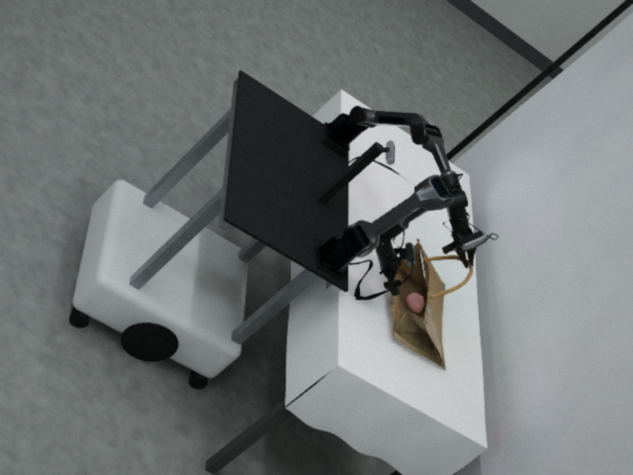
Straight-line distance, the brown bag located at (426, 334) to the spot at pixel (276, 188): 0.71 m.
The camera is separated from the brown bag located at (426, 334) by 4.46 m.
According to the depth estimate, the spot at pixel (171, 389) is 4.67 m from the camera.
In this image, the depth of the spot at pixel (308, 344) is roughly 4.32 m.
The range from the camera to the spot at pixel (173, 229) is 4.77 m.
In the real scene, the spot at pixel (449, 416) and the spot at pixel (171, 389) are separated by 0.99 m, point to point.
